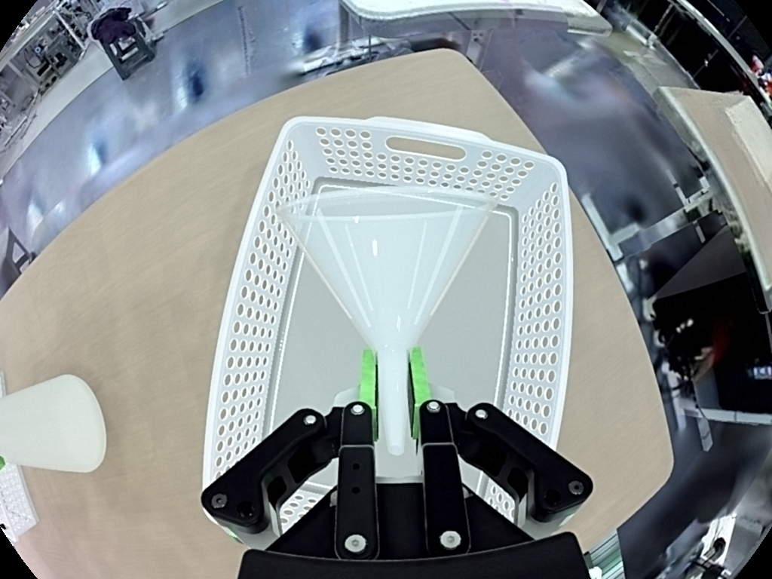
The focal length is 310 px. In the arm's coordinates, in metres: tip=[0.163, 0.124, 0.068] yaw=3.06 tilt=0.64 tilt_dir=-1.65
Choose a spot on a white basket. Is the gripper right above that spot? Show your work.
White basket: at (314, 353)
Going straight down, the gripper lands at: (389, 363)
Error right in the picture: about -0.061 m
Error up in the picture: about 0.007 m
Picture right, in the arm's axes = (cos(yaw), sin(yaw)) = (cos(3.06), sin(3.06)) = (-0.997, 0.082)
Picture up, in the arm's axes = (-sin(yaw), cos(yaw)) = (-0.082, -0.997)
Move = error right * picture right + error up * picture up = -0.061 * (-0.997, 0.082) + 0.007 * (-0.082, -0.997) = (0.060, -0.012) m
New position = tip + move = (0.163, 0.124) + (0.060, -0.012) = (0.223, 0.112) m
Length of the move = sqrt(0.060^2 + (-0.012)^2) = 0.061 m
Lined up (within 0.02 m)? 0.061 >= 0.02, so no
